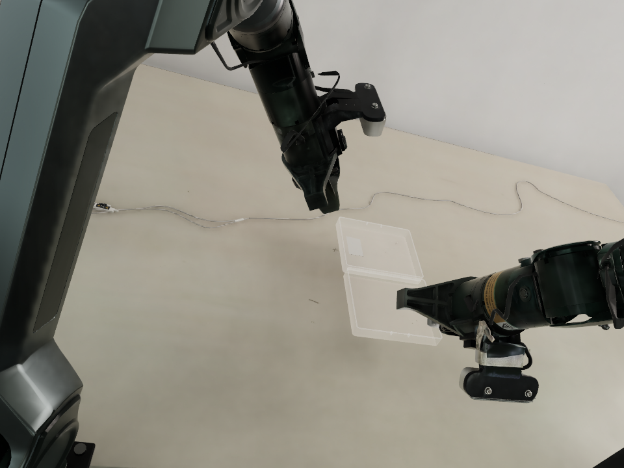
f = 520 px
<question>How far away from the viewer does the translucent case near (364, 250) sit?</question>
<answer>68.3 cm.</answer>
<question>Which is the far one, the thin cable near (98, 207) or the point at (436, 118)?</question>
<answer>The point at (436, 118).</answer>
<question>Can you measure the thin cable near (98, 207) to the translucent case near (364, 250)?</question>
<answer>33.8 cm.</answer>
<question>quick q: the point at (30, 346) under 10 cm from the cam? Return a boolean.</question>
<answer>False</answer>
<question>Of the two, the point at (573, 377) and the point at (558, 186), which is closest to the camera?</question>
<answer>The point at (573, 377).</answer>
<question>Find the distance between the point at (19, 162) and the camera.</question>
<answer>21.1 cm.</answer>
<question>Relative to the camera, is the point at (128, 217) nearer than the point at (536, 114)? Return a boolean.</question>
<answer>True</answer>
